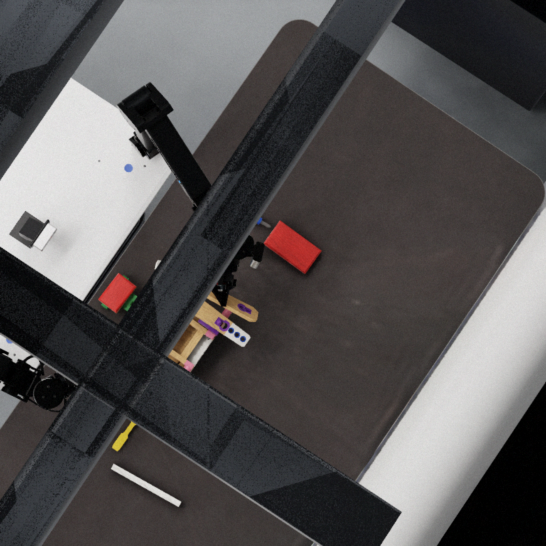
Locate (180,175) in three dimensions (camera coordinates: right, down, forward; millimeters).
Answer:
(-192, -201, 4258)

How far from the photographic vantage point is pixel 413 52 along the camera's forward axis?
17.980 feet

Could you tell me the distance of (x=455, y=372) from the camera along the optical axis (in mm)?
3895

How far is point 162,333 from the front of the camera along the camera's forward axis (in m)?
2.409

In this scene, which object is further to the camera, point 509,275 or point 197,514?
point 197,514

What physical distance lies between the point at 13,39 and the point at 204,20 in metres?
3.055

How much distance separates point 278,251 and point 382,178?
295mm

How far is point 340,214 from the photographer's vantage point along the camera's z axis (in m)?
4.661

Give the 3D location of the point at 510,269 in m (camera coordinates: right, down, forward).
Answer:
(0.505, -0.008, 4.369)

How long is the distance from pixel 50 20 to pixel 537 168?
3.153 m

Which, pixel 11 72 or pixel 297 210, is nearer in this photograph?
pixel 11 72

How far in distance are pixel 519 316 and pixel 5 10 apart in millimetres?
1179

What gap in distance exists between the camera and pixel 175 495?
15.000 feet

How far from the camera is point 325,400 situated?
4608 mm

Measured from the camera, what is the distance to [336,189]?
4.668m

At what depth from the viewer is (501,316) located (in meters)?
3.701

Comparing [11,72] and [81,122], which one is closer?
[11,72]
